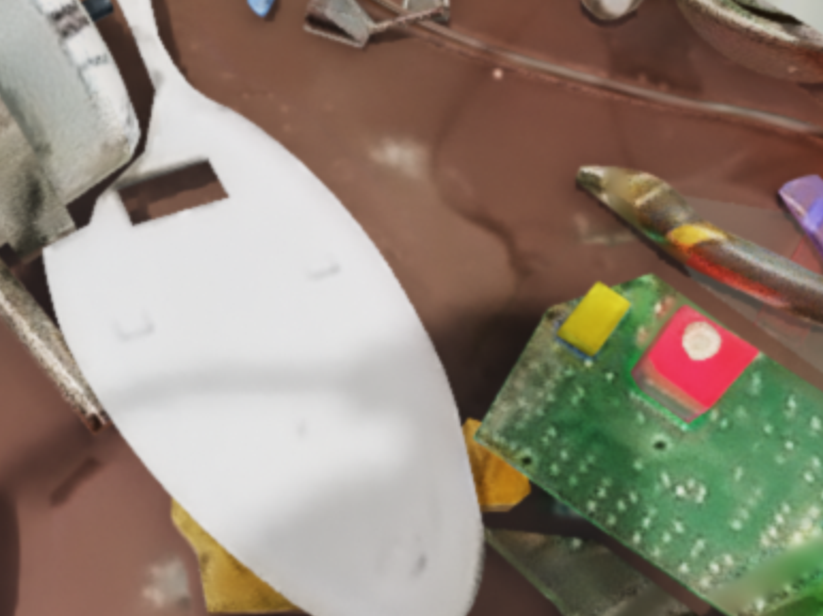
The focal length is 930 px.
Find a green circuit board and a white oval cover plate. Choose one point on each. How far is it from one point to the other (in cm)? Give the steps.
Green circuit board: pixel (647, 361), depth ≈ 26.4 cm
White oval cover plate: pixel (216, 374), depth ≈ 25.9 cm
Offset across the image ≈ 12.2 cm
Depth offset = 26.4 - 25.9 = 0.5 cm
Straight-line distance = √(offset across the image² + depth offset²) = √(12.2² + 0.5²) = 12.2 cm
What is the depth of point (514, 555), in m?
0.271
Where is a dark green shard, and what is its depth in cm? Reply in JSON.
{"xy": [627, 610], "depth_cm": 26.7}
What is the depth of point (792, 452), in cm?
26.8
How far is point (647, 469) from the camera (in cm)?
26.2
